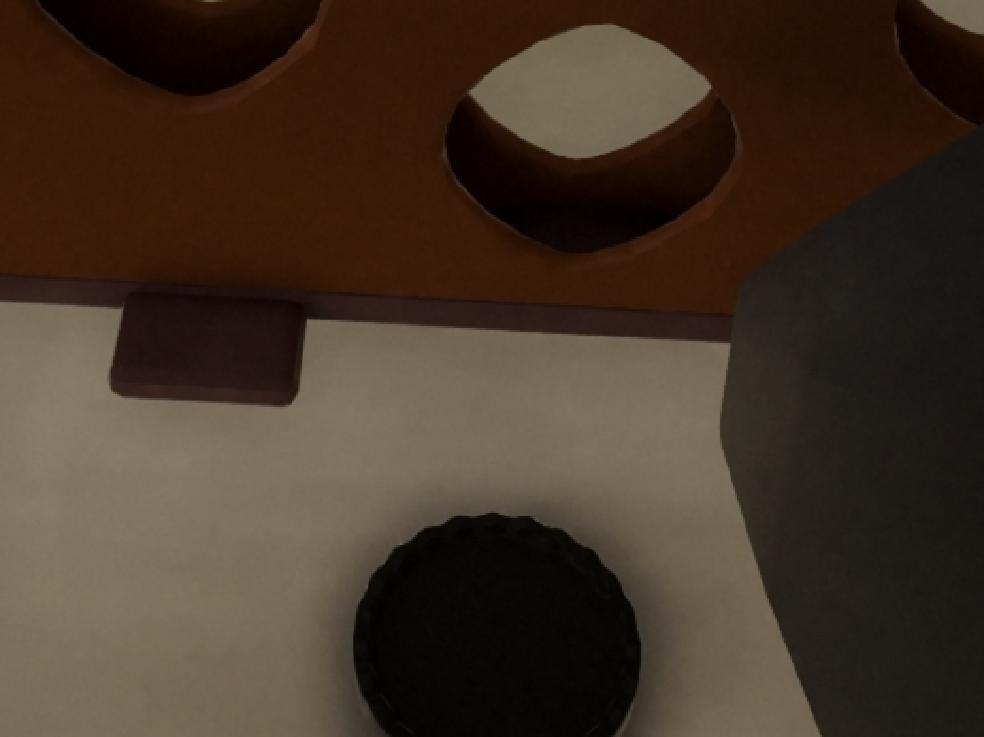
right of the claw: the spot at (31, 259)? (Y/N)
N
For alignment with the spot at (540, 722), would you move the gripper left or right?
right
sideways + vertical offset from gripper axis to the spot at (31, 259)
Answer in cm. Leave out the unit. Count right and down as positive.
(-3.1, 2.7)
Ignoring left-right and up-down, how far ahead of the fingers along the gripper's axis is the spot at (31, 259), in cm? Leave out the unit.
5.4
